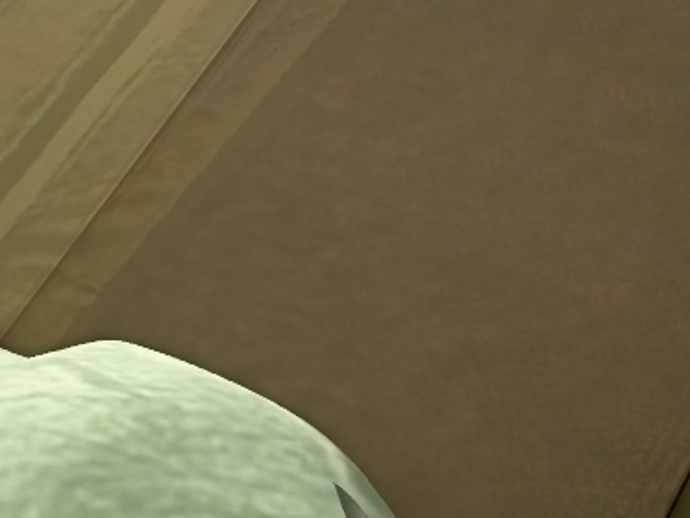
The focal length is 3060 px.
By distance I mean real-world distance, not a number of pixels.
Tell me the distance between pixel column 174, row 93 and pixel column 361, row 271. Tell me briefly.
They're about 6.3 centimetres apart.
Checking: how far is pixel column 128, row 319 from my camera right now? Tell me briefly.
About 59.1 centimetres.
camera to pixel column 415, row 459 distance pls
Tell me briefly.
56.6 centimetres.
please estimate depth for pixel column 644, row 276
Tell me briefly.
Maybe 59.9 centimetres.
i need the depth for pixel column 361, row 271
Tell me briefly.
Around 60.0 centimetres.
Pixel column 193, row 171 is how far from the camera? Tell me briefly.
61.9 centimetres from the camera.
